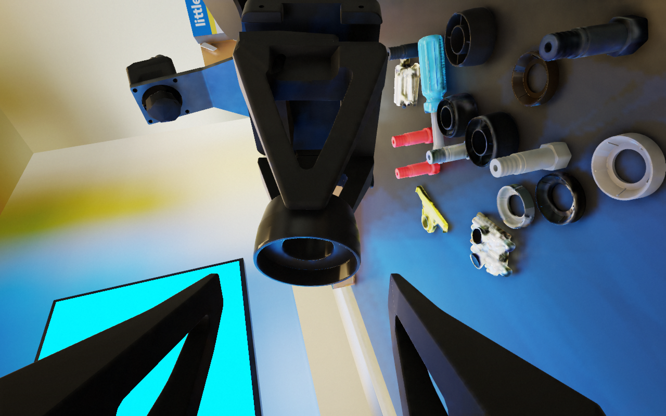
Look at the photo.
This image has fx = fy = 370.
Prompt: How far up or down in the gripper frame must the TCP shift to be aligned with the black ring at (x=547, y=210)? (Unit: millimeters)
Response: down 49 mm

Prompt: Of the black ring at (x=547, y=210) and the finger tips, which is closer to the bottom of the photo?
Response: the finger tips

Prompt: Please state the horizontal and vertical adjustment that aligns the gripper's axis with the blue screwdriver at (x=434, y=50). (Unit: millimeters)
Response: right 115 mm, up 51 mm

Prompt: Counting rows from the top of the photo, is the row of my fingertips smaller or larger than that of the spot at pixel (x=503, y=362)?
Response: smaller

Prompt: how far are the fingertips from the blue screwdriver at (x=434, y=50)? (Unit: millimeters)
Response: 335 mm

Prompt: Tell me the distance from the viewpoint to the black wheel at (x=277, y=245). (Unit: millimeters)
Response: 151 mm

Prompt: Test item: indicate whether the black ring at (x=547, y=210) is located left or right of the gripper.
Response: right

